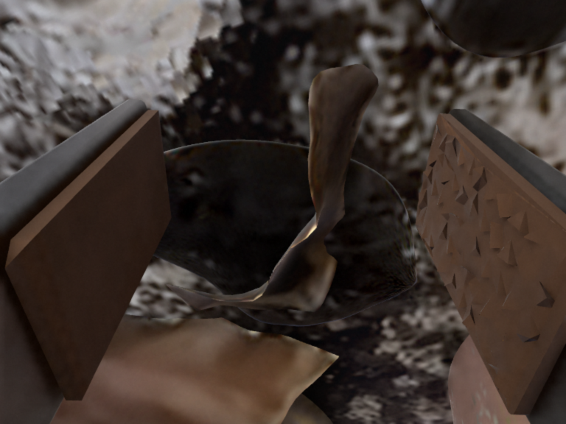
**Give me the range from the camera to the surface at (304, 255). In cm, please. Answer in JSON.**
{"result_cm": 11.3}

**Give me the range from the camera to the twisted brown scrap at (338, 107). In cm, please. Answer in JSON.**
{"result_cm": 8.6}

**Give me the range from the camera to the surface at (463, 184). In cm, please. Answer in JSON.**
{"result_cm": 6.9}

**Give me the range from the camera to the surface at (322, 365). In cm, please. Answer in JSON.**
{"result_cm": 13.0}

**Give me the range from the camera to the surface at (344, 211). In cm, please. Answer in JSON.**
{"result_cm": 10.7}

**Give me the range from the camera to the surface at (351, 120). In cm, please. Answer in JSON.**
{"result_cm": 9.0}

